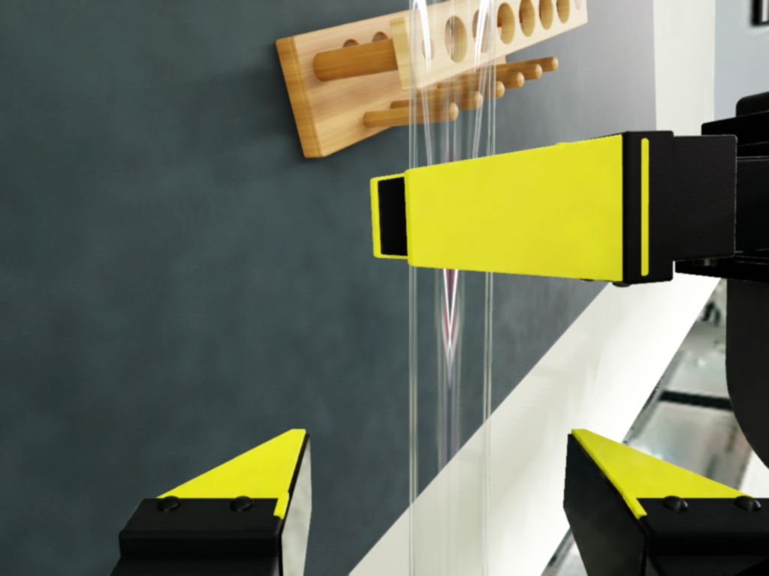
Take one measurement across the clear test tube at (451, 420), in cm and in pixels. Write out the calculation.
Real size ≈ 1.8 cm
Edge pixels: (409, 420), (490, 420)
Size in the image = 490 − 409 = 81 px
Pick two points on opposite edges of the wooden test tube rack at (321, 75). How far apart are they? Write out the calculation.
Real size ≈ 6.6 cm
Edge pixels: (341, 24), (367, 137)
Size in the image = √((367 − 341)² + (137 − 24)²) = 116 px
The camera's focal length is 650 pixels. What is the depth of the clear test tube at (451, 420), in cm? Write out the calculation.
Distance = focal length × real size / size in the image = 650 × 1.8 / 81 = 14.4 cm
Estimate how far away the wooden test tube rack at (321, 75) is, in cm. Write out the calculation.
Distance = focal length × real size / size in the image = 650 × 6.6 / 116 = 37.0 cm
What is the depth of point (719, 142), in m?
0.117
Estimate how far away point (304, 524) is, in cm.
12.3
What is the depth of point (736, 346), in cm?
19.7
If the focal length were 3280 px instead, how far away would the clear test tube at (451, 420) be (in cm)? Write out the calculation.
Distance = focal length × real size / size in the image = 3280 × 1.8 / 81 = 72.9 cm
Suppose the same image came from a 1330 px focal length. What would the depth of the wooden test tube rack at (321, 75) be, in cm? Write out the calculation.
Distance = focal length × real size / size in the image = 1330 × 6.6 / 116 = 75.7 cm
